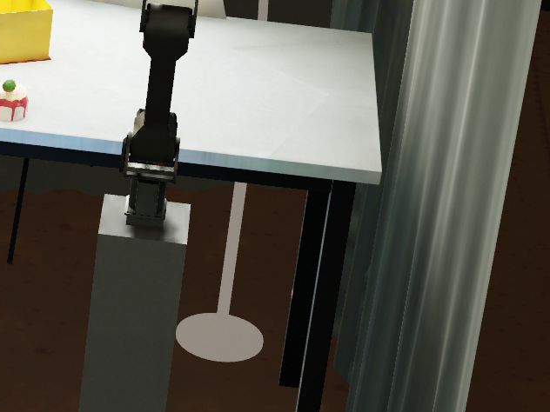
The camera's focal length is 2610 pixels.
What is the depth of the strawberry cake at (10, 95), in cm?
445.6
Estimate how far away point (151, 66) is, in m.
3.954
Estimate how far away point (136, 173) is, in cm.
409.4
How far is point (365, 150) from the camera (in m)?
4.446
